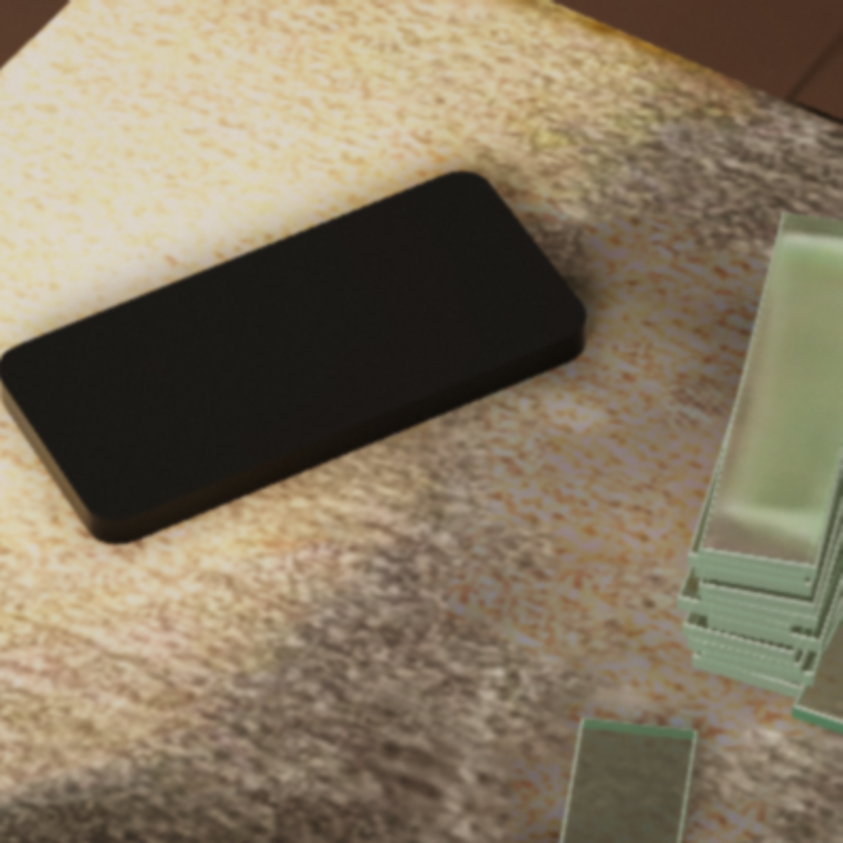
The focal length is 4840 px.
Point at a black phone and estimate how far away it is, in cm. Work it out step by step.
Location: (243, 349)
Edge pixels: (38, 458), (545, 255)
Size in pixels = √((545 − 38)² + (458 − 255)²) = 546 px
Actual size ≈ 15.4 cm
Depth = focal length × actual size ÷ size in pixels = 4840 × 15.4 ÷ 546 = 136.5 cm
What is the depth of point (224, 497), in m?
1.292
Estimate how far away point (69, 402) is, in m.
1.309
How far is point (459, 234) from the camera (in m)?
1.342
